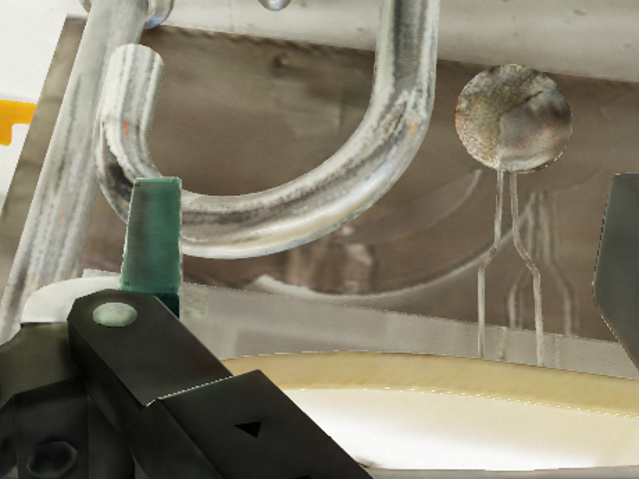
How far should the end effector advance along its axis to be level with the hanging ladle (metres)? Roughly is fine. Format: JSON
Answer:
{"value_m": 0.22}
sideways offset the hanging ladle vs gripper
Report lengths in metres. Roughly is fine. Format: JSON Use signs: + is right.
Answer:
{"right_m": 0.09}
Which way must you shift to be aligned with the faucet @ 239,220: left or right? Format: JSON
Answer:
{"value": "left"}
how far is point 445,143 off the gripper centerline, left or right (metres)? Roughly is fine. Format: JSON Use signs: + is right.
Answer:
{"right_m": 0.08}
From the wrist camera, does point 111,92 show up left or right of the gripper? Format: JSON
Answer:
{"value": "left"}
